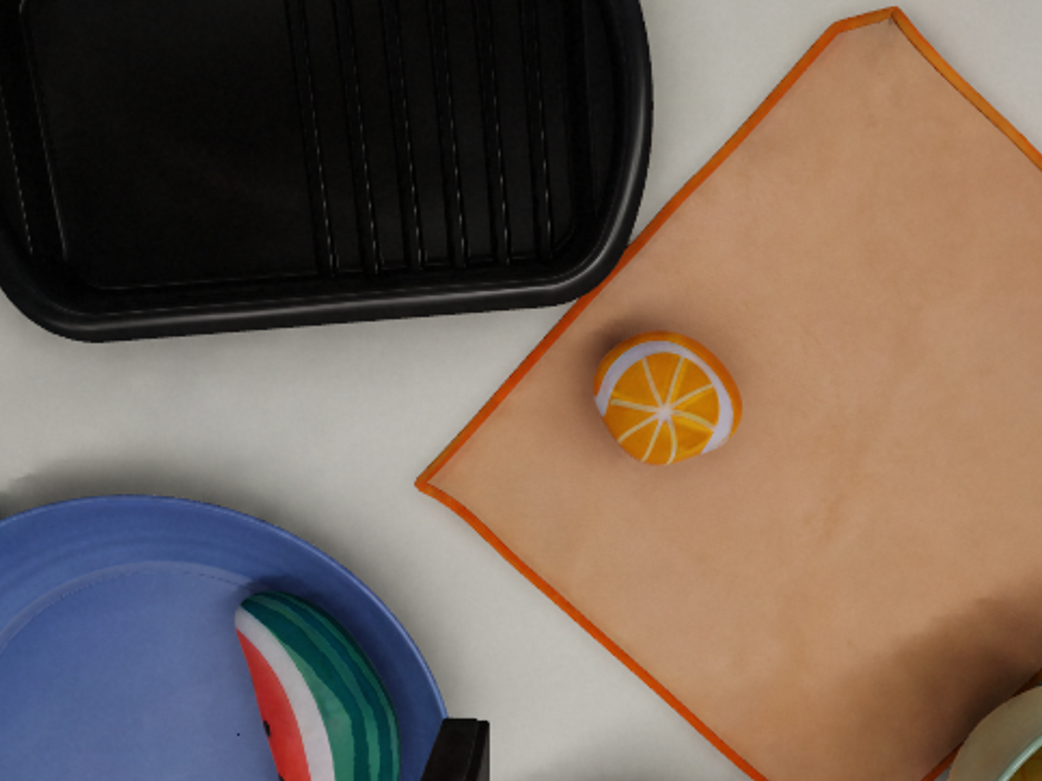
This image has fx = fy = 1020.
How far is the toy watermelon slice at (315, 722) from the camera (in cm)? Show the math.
Physical span ≈ 5.3 cm
Edge pixels: (265, 735), (394, 703)
Span in pixels = √((394 − 265)² + (735 − 703)²) = 133 px
Depth = focal length × physical span / span in pixels = 1020 × 5.3 / 133 = 40.6 cm
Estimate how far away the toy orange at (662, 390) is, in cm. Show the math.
Physical span ≈ 5.4 cm
Edge pixels: (635, 334), (696, 457)
Span in pixels = √((696 − 635)² + (457 − 334)²) = 137 px
Depth = focal length × physical span / span in pixels = 1020 × 5.4 / 137 = 40.2 cm
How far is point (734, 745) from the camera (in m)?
0.473
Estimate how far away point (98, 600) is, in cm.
43.1
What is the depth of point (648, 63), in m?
0.377
